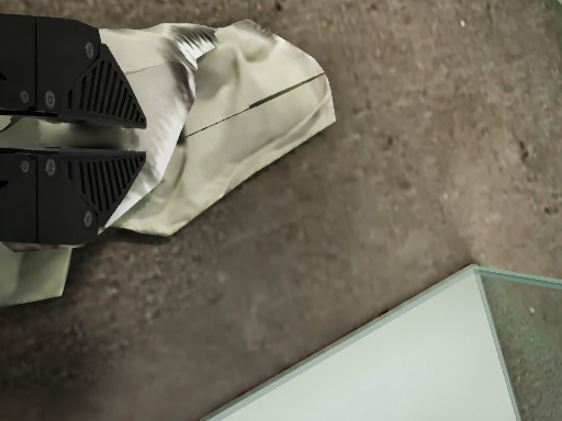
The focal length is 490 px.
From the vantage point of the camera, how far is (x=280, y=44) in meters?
0.305

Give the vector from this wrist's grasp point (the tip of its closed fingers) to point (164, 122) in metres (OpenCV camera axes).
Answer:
(0.014, -0.012, 0.027)

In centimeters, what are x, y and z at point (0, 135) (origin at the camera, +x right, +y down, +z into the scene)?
(-11.2, -3.0, 19.6)

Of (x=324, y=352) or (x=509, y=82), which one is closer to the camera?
(x=324, y=352)

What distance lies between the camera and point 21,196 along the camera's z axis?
0.124 m

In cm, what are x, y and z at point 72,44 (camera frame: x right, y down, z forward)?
(-6.1, -4.8, 14.3)

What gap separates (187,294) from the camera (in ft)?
1.015

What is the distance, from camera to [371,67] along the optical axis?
362 mm

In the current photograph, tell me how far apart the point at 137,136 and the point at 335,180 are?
0.170 metres

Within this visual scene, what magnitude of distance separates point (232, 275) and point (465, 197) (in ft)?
0.680

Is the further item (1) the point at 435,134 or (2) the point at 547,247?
(2) the point at 547,247

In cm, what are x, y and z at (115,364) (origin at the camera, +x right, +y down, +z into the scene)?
(-9.8, 9.2, 29.3)

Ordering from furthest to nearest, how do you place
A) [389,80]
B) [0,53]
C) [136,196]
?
[389,80] → [136,196] → [0,53]

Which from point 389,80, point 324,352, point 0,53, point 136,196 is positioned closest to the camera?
point 0,53

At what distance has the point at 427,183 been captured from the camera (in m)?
0.386

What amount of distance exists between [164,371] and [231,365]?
44 mm

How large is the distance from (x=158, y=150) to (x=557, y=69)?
0.386 metres

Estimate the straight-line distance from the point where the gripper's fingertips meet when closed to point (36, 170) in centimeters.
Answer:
7.5

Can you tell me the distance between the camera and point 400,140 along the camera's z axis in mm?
374

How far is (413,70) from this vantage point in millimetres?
378

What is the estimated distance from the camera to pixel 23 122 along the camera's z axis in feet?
0.644

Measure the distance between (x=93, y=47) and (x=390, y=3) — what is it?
275 millimetres

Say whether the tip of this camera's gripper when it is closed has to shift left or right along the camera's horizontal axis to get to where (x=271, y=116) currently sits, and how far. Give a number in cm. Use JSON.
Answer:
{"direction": "right", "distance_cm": 6.3}

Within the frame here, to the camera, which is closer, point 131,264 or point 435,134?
point 131,264

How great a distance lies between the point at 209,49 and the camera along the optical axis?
28.3 cm

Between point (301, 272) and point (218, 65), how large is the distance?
0.148 metres

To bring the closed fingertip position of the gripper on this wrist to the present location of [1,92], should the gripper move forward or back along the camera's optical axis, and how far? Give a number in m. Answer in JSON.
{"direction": "back", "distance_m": 0.090}
